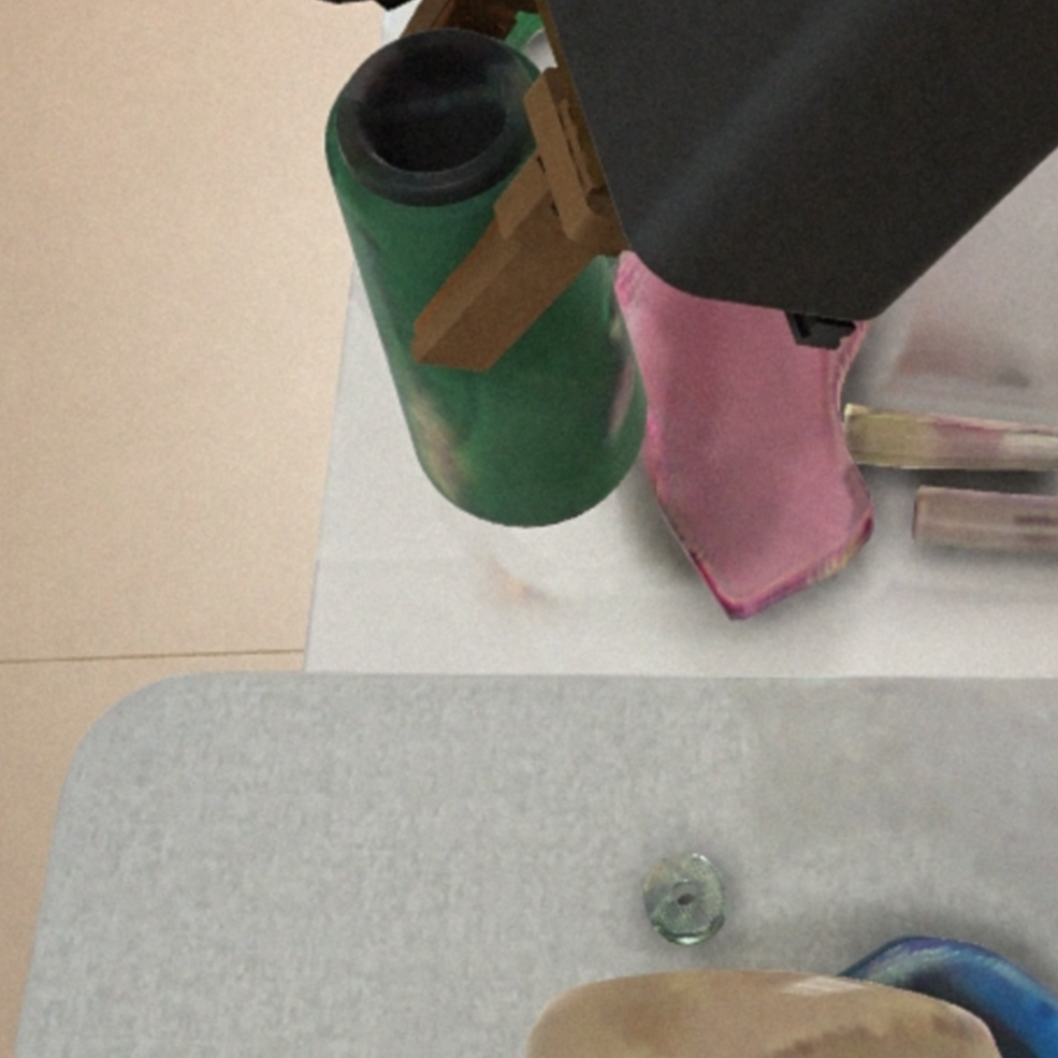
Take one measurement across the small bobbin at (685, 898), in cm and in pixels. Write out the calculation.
Real size ≈ 2.2 cm
Edges: (685, 854), (685, 943)
Size in the image = 943 - 854 = 89 px
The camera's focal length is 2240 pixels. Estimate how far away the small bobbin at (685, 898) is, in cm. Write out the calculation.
Distance from the camera = focal length * real size / size in the image = 2240 * 2.2 / 89 = 55.4 cm
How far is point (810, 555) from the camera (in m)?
0.630
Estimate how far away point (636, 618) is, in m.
0.651
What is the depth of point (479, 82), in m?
0.361
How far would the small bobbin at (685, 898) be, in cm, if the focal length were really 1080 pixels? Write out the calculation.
Distance from the camera = focal length * real size / size in the image = 1080 * 2.2 / 89 = 26.7 cm
